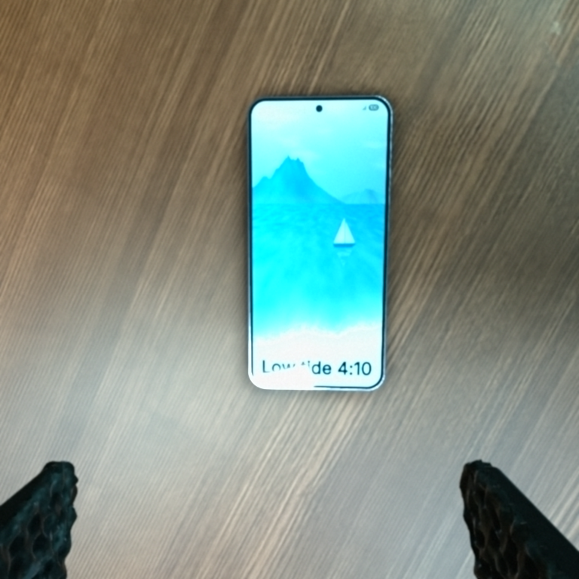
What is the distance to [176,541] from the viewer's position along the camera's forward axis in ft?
0.871

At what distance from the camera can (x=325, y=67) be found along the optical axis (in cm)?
23.3

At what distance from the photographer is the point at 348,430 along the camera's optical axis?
0.255m

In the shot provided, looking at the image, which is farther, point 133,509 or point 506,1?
point 133,509

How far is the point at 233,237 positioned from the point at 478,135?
0.134 m

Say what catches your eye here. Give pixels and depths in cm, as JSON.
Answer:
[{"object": "phone", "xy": [323, 175], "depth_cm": 23.1}]

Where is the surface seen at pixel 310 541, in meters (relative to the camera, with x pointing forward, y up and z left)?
(0.263, -0.142, -0.012)

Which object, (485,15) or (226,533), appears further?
(226,533)

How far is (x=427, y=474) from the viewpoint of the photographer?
25.7 cm

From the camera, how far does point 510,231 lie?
24.0cm

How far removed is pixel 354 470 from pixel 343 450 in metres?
0.013

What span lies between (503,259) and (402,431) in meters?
0.106

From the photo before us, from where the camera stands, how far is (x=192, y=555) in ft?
0.873

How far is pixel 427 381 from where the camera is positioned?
9.88 inches

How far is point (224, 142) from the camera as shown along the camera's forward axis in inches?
9.40

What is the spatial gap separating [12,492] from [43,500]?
8.47 inches

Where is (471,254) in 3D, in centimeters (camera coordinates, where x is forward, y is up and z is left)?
(24.2, 1.8, -9.4)
